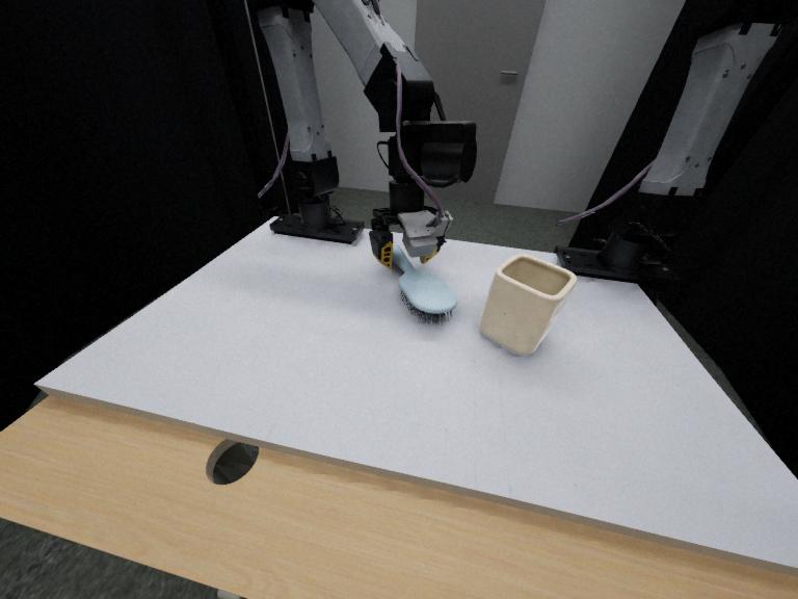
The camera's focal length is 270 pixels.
Am I right that the beige square cup at 537,305 is wider than 60mm? Answer yes or no. Yes
Give me the longest visible dimension of the beige square cup at 537,305. Reply in plain English. Roughly 125mm.
Could you check which is nearer to the camera, the light blue hairbrush at 436,297 or the beige square cup at 537,305? Reply in plain English. Closer: the beige square cup
how far is the beige square cup at 537,305 from the light blue hairbrush at 436,297 in real life
Reply in plain English. Just about 128mm.
